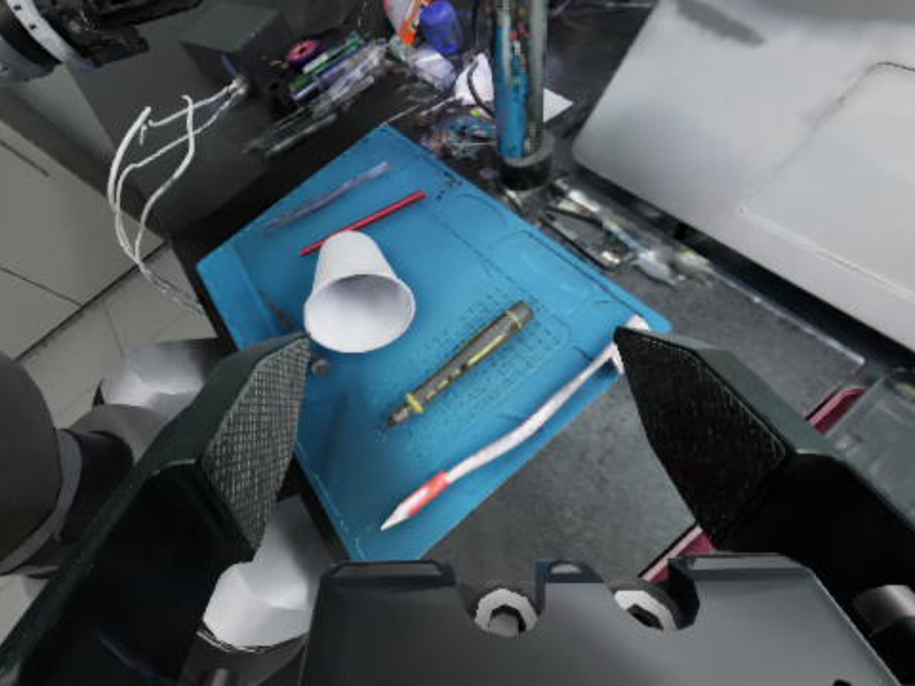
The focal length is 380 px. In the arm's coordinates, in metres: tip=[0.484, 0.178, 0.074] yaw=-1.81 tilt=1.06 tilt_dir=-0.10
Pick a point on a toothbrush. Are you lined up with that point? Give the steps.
Toothbrush: pixel (523, 427)
Going straight down, the gripper lands at: (502, 432)
Gap right in the image: about 0.013 m
Gap up in the image: about -0.001 m
Image right, in the arm's axes = (cos(yaw), sin(yaw)) = (cos(-1.81), sin(-1.81)) = (-0.237, -0.972)
Image up, in the arm's axes = (-sin(yaw), cos(yaw)) = (0.972, -0.237)
Move = gap right * image right + gap up * image up = 0.013 * (-0.237, -0.972) + (-0.001) * (0.972, -0.237) = (-0.004, -0.012) m
Target = tip + move = (0.484, 0.178) + (-0.004, -0.012) = (0.480, 0.166) m
Distance to move = sqrt((-0.004)^2 + (-0.012)^2) = 0.013 m
Lined up (within 0.02 m)? 0.013 < 0.02, so yes
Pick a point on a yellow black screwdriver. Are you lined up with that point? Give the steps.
Yellow black screwdriver: pixel (485, 342)
Going straight down, the gripper lands at: (502, 432)
Gap right in the image: about -0.004 m
Gap up in the image: about 0.053 m
Image right, in the arm's axes = (cos(yaw), sin(yaw)) = (cos(-1.81), sin(-1.81)) = (-0.237, -0.972)
Image up, in the arm's axes = (-sin(yaw), cos(yaw)) = (0.972, -0.237)
Move = gap right * image right + gap up * image up = -0.004 * (-0.237, -0.972) + 0.053 * (0.972, -0.237) = (0.052, -0.009) m
Target = tip + move = (0.484, 0.178) + (0.052, -0.009) = (0.536, 0.169) m
Distance to move = sqrt(0.052^2 + (-0.009)^2) = 0.053 m
Lined up (within 0.02 m)? 0.053 >= 0.02, so no
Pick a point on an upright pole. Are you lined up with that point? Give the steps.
Upright pole: pixel (532, 170)
Going straight down, the gripper lands at: (502, 432)
Gap right in the image: about 0.042 m
Gap up in the image: about 0.187 m
Image right, in the arm's axes = (cos(yaw), sin(yaw)) = (cos(-1.81), sin(-1.81)) = (-0.237, -0.972)
Image up, in the arm's axes = (-sin(yaw), cos(yaw)) = (0.972, -0.237)
Move = gap right * image right + gap up * image up = 0.042 * (-0.237, -0.972) + 0.187 * (0.972, -0.237) = (0.172, -0.085) m
Target = tip + move = (0.484, 0.178) + (0.172, -0.085) = (0.656, 0.093) m
Distance to move = sqrt(0.172^2 + (-0.085)^2) = 0.192 m
Lined up (within 0.02 m)? 0.192 >= 0.02, so no
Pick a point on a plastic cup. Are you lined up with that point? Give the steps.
Plastic cup: pixel (359, 303)
Going straight down, the gripper lands at: (502, 432)
Gap right in the image: about -0.097 m
Gap up in the image: about 0.102 m
Image right, in the arm's axes = (cos(yaw), sin(yaw)) = (cos(-1.81), sin(-1.81)) = (-0.237, -0.972)
Image up, in the arm's axes = (-sin(yaw), cos(yaw)) = (0.972, -0.237)
Move = gap right * image right + gap up * image up = -0.097 * (-0.237, -0.972) + 0.102 * (0.972, -0.237) = (0.122, 0.070) m
Target = tip + move = (0.484, 0.178) + (0.122, 0.070) = (0.606, 0.248) m
Distance to move = sqrt(0.122^2 + 0.070^2) = 0.141 m
Lined up (within 0.02 m)? 0.141 >= 0.02, so no
